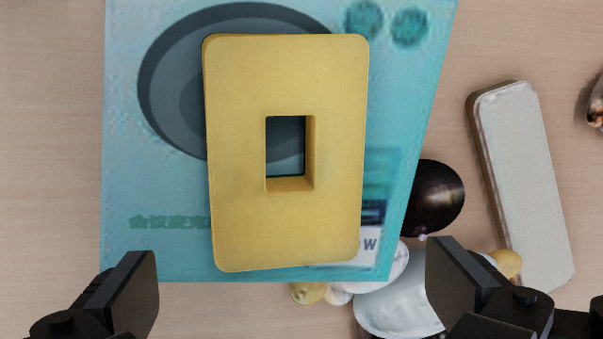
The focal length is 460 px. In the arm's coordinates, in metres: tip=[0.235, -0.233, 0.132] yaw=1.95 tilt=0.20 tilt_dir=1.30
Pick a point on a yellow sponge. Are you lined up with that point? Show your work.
Yellow sponge: at (258, 86)
Spot straight below the gripper: (270, 203)
Offset right in the picture ≈ -0.002 m
Offset up in the picture ≈ 0.050 m
Picture right, in the arm's axes = (cos(yaw), sin(yaw)) = (cos(1.95), sin(1.95)) = (-0.370, 0.929)
Picture up, in the arm's axes = (-sin(yaw), cos(yaw)) = (-0.929, -0.370)
Move = offset right × picture right + offset up × picture up = -0.002 × (-0.370, 0.929) + 0.050 × (-0.929, -0.370) = (-0.046, -0.020) m
Goal = tip + move = (0.235, -0.233) + (-0.046, -0.020) = (0.189, -0.253) m
Distance to move = √((-0.046)² + (-0.020)²) = 0.050 m
Lined up (within 0.02 m)? 0.050 ≥ 0.02, so no
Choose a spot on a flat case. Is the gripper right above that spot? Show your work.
Flat case: at (513, 198)
Spot straight below the gripper: (270, 203)
Offset right in the picture ≈ 0.192 m
Offset up in the picture ≈ -0.060 m
Picture right, in the arm's axes = (cos(yaw), sin(yaw)) = (cos(1.95), sin(1.95)) = (-0.370, 0.929)
Picture up, in the arm's axes = (-sin(yaw), cos(yaw)) = (-0.929, -0.370)
Move = offset right × picture right + offset up × picture up = 0.192 × (-0.370, 0.929) + (-0.060) × (-0.929, -0.370) = (-0.015, 0.201) m
Goal = tip + move = (0.235, -0.233) + (-0.015, 0.201) = (0.220, -0.032) m
Distance to move = √((-0.015)² + 0.201²) = 0.202 m
Lined up (within 0.02 m)? 0.202 ≥ 0.02, so no
